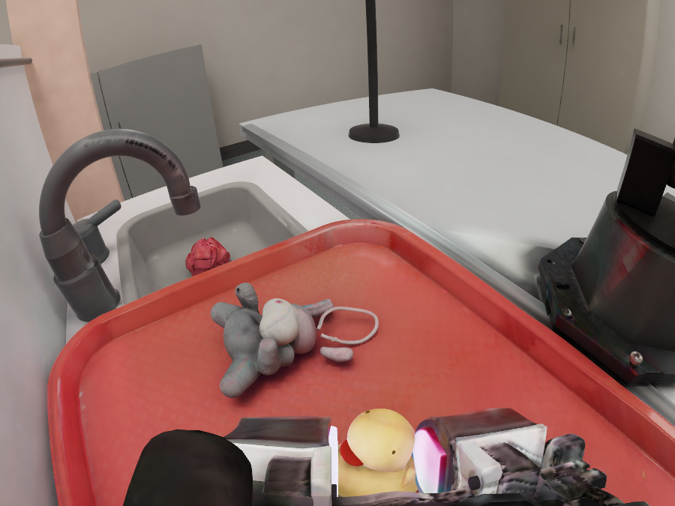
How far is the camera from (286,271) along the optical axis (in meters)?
0.288

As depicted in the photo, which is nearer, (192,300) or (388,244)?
(192,300)

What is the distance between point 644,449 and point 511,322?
125 mm

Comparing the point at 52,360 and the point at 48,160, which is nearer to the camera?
the point at 52,360

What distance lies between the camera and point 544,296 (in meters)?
0.239

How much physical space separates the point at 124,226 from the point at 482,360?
1.285ft

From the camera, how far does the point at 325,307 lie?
0.233m

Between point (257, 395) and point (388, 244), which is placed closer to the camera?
point (257, 395)

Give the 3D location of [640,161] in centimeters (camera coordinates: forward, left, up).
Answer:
(16.2, -18.5, 5.6)

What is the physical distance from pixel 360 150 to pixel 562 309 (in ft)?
1.156

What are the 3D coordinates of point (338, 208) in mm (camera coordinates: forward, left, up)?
(1884, -6, 235)

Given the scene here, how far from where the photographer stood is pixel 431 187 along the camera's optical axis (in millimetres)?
385

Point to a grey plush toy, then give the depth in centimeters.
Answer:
(271, 332), 18.8 centimeters

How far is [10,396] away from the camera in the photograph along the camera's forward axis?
12.7cm

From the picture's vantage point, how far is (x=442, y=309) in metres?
0.246

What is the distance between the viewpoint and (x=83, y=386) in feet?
0.637

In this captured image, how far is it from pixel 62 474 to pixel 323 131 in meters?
0.551

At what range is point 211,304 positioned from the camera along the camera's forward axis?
26.0cm
